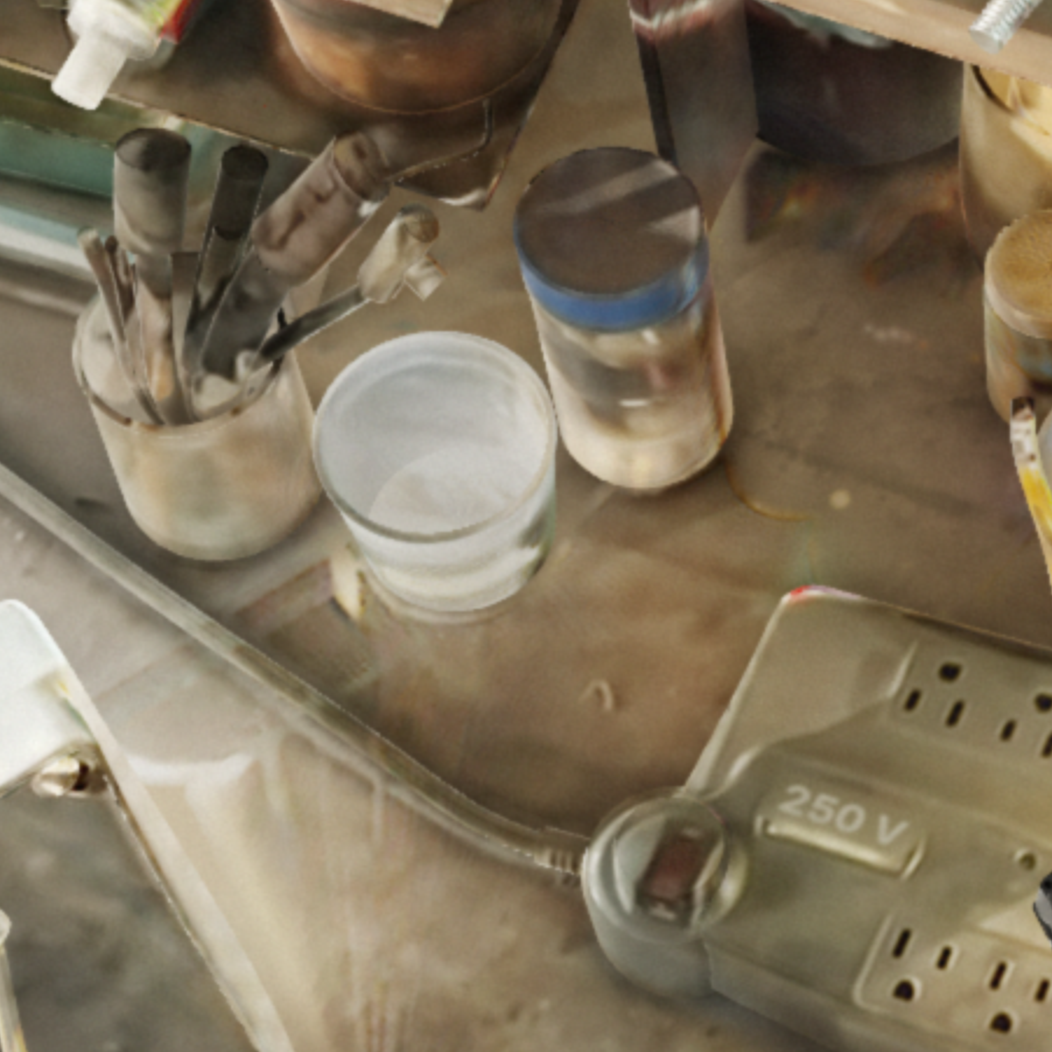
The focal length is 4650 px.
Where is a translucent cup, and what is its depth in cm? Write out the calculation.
Position in the image: (463, 460)
Edge pixels: (435, 331), (435, 608)
Size in pixels = 608 - 331 = 277 px
Physical size ≈ 7.7 cm
Distance from the camera = focal length * physical size / size in pixels = 4650 * 7.7 / 277 = 129.3 cm
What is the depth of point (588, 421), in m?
1.302
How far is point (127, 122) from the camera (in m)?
1.345
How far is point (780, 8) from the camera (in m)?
1.304
